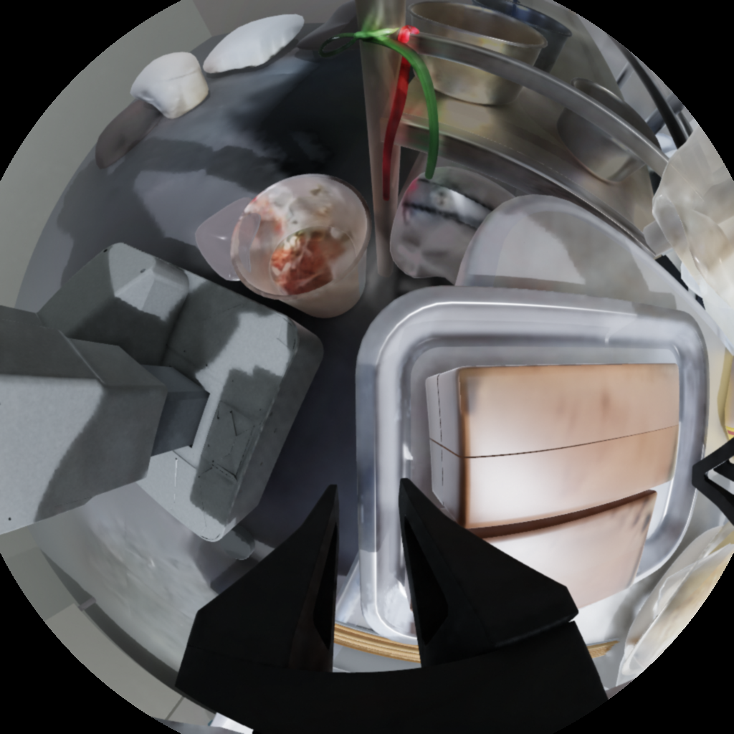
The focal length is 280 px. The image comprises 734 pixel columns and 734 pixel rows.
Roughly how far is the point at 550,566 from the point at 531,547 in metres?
0.02

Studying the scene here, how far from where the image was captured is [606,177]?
0.19 metres

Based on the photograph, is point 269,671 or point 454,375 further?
point 454,375

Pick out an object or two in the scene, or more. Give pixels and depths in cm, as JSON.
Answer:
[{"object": "brown rectangular block", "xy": [562, 416], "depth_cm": 7.8}]

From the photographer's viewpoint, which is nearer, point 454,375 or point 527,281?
point 454,375

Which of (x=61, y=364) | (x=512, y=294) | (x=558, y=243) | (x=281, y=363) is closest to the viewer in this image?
(x=512, y=294)

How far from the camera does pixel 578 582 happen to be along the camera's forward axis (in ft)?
0.25

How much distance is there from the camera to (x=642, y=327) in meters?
0.11

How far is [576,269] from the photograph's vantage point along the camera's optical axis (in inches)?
5.15

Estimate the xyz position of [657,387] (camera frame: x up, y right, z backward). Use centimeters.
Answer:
(-0.9, 12.2, -7.4)

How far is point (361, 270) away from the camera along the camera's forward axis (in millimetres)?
534

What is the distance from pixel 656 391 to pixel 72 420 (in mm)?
436

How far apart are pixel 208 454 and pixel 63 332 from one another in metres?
0.35

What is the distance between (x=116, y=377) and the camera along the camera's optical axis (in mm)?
251

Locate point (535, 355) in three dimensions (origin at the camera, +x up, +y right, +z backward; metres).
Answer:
(0.006, 0.084, -0.124)

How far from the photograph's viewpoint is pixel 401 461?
12.6 cm

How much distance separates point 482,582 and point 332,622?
6.1cm

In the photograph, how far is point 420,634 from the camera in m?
0.06
